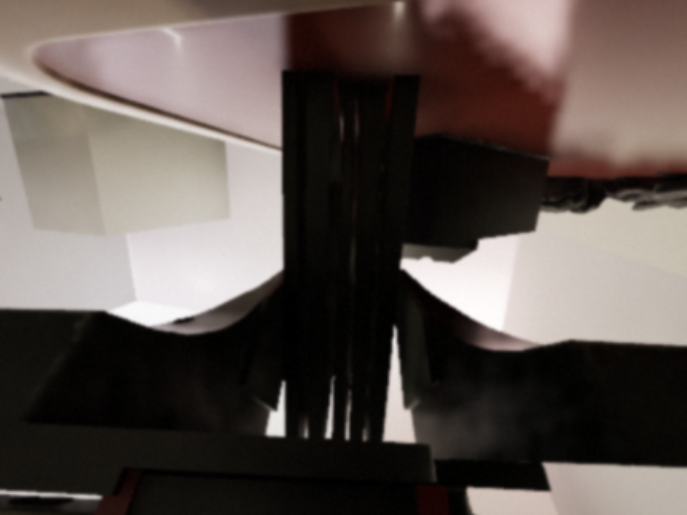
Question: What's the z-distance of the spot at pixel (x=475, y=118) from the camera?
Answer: 0.143 metres, roughly.

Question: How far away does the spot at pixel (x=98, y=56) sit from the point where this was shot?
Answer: The spot at pixel (x=98, y=56) sits about 0.088 metres away.

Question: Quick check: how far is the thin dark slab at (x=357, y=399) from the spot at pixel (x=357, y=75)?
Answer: Estimated: 0.128 metres.

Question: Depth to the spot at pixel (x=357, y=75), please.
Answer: It's 0.094 metres away.

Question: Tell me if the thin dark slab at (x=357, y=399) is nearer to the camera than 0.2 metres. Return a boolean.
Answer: true

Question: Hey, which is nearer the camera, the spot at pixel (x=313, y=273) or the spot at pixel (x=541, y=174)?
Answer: the spot at pixel (x=313, y=273)

